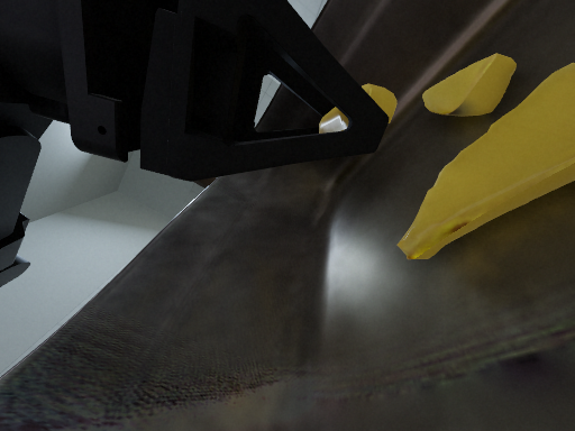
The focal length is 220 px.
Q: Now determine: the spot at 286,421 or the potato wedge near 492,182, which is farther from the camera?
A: spot at 286,421
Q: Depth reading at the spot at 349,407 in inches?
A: 3.0
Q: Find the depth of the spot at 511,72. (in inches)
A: 3.8
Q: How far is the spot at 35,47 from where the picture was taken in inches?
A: 3.0
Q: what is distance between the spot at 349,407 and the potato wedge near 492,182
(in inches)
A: 3.3
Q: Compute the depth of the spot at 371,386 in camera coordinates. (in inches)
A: 2.9
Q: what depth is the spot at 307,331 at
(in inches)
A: 4.5
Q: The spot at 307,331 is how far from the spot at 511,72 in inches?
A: 6.0
